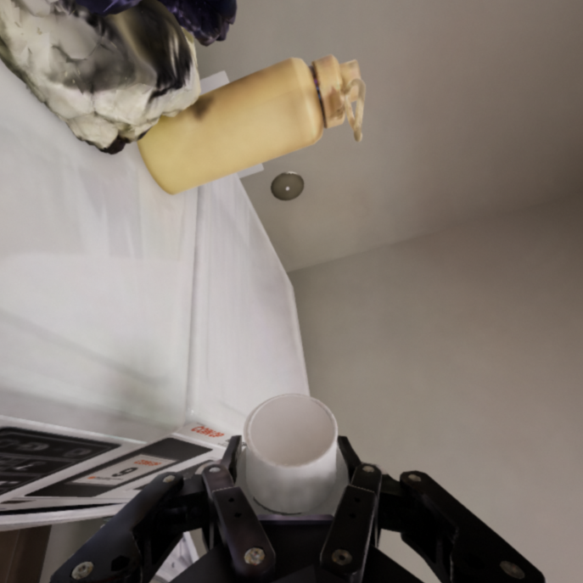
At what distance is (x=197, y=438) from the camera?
1.242 ft

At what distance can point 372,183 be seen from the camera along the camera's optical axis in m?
1.058

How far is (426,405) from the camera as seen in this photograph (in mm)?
988

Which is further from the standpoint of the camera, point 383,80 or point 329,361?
point 329,361

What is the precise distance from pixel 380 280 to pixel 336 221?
0.289 meters

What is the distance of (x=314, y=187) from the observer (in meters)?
1.041

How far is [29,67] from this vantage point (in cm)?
21.8

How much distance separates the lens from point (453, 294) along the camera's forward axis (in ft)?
3.748

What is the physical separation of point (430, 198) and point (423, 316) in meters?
0.422

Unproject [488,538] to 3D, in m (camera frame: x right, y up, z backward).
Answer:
(0.064, -0.080, -0.103)

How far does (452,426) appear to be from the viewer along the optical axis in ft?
3.092

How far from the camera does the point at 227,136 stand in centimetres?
34.8

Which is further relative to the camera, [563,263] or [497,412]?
[563,263]

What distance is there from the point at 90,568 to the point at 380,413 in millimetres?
1030

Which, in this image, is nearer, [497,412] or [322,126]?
[322,126]

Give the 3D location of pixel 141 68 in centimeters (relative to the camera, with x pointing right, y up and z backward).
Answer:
(-12.0, 17.8, -25.3)

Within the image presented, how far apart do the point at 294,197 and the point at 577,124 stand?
86.9 centimetres

